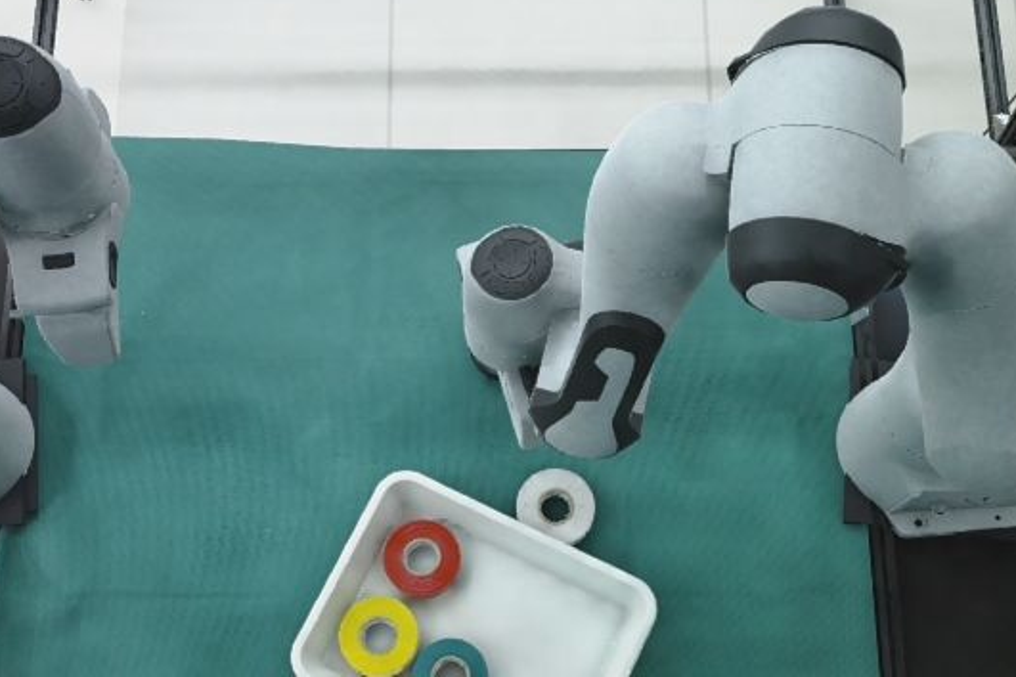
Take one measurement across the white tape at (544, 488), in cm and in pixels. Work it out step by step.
Actual size: about 7.6 cm
Edge pixels: (523, 485), (593, 520)
Apparent size = sqrt((593 - 523)^2 + (520 - 485)^2) = 78 px
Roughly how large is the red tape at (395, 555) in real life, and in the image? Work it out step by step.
Actual size: about 7.7 cm
Edge pixels: (421, 518), (421, 598)
Apparent size = 598 - 518 = 80 px
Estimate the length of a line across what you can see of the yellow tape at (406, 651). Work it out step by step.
Actual size: about 7.6 cm
Edge pixels: (339, 636), (419, 636)
Apparent size = 419 - 339 = 80 px
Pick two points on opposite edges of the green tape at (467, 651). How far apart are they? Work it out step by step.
Actual size: about 6.3 cm
Edge pixels: (417, 657), (484, 657)
Apparent size = 484 - 417 = 67 px
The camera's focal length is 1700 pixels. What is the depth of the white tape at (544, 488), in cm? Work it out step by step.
Distance = focal length * actual size / apparent size = 1700 * 7.6 / 78 = 165.6 cm
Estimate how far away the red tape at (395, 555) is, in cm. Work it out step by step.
Distance = focal length * actual size / apparent size = 1700 * 7.7 / 80 = 163.6 cm
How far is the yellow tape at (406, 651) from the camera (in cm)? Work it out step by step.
Distance = focal length * actual size / apparent size = 1700 * 7.6 / 80 = 161.5 cm
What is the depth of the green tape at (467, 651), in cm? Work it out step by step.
Distance = focal length * actual size / apparent size = 1700 * 6.3 / 67 = 159.9 cm
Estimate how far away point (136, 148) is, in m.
1.81
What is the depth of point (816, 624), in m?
1.65
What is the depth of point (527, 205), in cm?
179.6
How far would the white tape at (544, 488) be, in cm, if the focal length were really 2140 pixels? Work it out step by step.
Distance = focal length * actual size / apparent size = 2140 * 7.6 / 78 = 208.5 cm
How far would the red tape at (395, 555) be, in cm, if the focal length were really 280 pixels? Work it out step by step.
Distance = focal length * actual size / apparent size = 280 * 7.7 / 80 = 26.9 cm
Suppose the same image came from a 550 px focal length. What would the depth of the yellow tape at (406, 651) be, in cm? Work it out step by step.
Distance = focal length * actual size / apparent size = 550 * 7.6 / 80 = 52.2 cm
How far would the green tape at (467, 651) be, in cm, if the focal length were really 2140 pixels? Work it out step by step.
Distance = focal length * actual size / apparent size = 2140 * 6.3 / 67 = 201.2 cm
